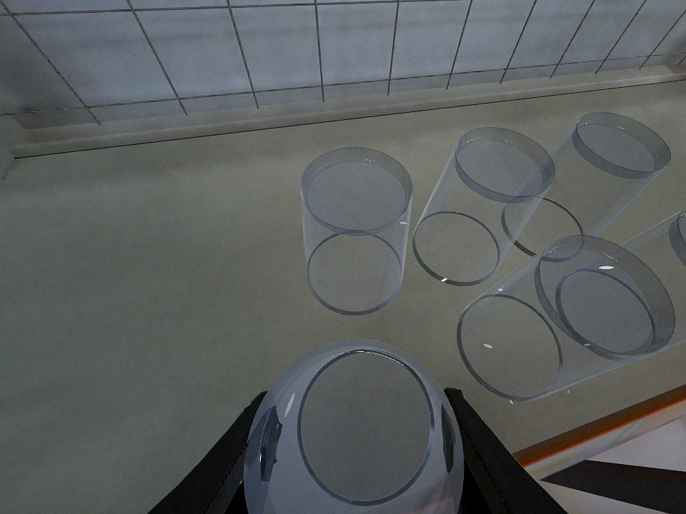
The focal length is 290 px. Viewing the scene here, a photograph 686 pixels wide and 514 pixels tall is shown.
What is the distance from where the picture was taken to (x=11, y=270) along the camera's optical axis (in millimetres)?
220

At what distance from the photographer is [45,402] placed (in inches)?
6.93

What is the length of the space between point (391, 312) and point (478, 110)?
25.5 cm

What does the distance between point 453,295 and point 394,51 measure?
267 mm

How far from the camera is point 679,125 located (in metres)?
0.29

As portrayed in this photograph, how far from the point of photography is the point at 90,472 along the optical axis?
15.8 cm

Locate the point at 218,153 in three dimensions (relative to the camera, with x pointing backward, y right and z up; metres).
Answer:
(-0.274, -0.104, 0.091)

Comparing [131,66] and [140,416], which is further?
[131,66]

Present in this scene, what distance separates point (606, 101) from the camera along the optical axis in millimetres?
312

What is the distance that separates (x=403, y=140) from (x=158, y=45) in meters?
0.23

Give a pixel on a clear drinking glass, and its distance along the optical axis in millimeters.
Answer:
[564,332], 100 millimeters

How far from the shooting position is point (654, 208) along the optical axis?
8.99 inches

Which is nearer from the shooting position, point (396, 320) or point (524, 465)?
point (524, 465)

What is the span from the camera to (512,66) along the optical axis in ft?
1.12

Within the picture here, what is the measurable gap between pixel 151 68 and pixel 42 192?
0.447ft

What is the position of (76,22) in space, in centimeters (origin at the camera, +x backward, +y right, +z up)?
(-25.3, -19.8, 17.9)

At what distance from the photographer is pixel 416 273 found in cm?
20.6

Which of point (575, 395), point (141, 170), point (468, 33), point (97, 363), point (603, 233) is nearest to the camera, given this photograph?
point (575, 395)
